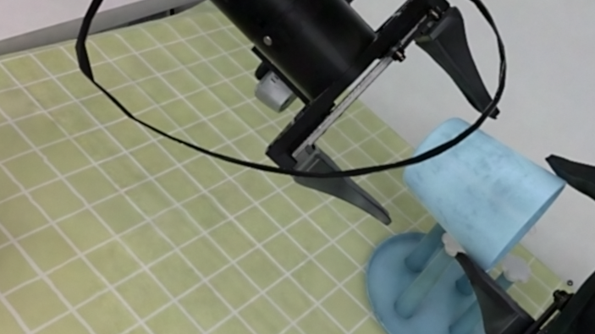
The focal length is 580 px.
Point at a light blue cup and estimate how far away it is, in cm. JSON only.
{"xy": [484, 198], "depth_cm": 34.4}
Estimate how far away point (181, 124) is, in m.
0.740
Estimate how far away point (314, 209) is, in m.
0.725
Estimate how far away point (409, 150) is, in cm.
86.0
